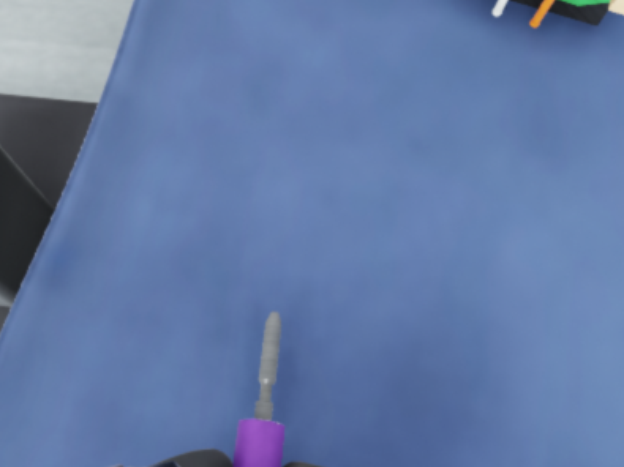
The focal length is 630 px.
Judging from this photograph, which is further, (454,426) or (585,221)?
(585,221)

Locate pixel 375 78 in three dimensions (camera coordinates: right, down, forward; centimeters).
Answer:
(2.6, -6.4, 26.2)

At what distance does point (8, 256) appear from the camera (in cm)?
73.8

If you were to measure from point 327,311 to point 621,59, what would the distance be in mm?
163

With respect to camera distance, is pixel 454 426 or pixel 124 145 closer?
pixel 454 426

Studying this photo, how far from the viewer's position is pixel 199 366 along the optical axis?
21.7 centimetres

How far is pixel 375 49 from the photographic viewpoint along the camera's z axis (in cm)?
26.6

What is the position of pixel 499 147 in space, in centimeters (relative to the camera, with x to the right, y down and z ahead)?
(7.3, -3.4, 25.2)

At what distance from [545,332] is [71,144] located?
81.8cm

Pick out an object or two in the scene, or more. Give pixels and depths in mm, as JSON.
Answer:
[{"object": "purple cylinder", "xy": [264, 453], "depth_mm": 170}]

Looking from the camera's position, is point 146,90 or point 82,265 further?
point 146,90

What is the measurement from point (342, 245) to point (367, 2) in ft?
0.37

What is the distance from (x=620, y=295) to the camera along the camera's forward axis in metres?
0.23

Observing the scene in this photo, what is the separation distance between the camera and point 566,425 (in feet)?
0.71

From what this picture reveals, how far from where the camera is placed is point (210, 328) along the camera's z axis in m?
0.22

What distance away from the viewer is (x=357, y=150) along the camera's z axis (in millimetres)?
250

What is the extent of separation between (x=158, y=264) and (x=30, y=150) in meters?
0.77

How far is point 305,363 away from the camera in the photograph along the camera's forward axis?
0.22 m
